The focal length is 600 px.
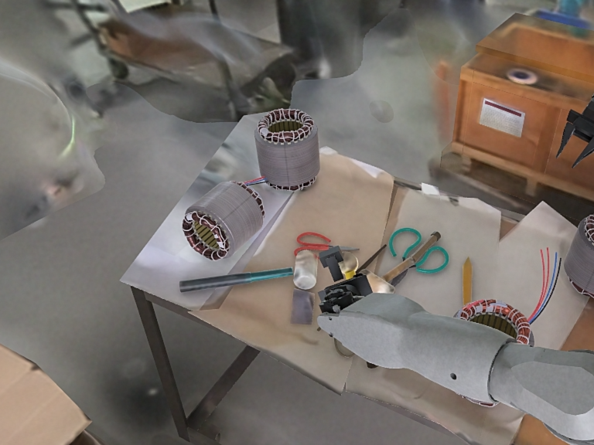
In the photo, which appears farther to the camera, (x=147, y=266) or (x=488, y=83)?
(x=488, y=83)

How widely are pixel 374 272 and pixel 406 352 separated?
46.2cm

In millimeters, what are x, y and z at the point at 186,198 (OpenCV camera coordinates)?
(-288, -62, 1583)

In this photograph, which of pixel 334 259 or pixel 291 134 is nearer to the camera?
pixel 334 259

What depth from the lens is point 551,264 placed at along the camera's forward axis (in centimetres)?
132.6

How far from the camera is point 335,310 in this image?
39.46 inches

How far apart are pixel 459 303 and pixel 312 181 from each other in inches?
20.84

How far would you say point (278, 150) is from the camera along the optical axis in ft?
4.87

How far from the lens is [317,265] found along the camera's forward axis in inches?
53.87

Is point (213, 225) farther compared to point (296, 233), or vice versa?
point (296, 233)

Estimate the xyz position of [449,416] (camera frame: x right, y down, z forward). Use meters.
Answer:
(0.275, 0.350, 1.061)

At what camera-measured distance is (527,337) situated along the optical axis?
99.3cm

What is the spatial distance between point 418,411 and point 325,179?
0.73m

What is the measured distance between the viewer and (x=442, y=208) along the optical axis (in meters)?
1.51

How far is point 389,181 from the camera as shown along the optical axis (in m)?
1.60

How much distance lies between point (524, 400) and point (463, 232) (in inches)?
28.70

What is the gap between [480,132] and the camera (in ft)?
8.87

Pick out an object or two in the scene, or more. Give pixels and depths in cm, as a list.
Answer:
- teal handled mallet (241, 277): 131.7 cm
- upright stator (287, 166): 151.2 cm
- wooden handled mallet (377, 284): 126.4 cm
